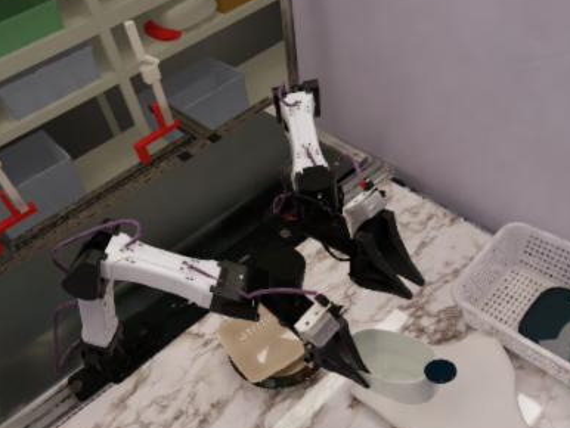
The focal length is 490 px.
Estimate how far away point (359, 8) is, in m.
1.19
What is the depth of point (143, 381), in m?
1.06
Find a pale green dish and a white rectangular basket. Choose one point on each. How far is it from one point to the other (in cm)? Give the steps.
Pale green dish: at (396, 357), depth ≈ 78.2 cm
White rectangular basket: at (516, 235), depth ≈ 106.7 cm
Offset in the image plane ≈ 38.7 cm
Depth offset = 106.7 - 78.2 = 28.5 cm
Straight-line distance = √(offset in the image plane² + depth offset²) = √(38.7² + 28.5²) = 48.1 cm
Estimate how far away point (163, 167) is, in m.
1.59
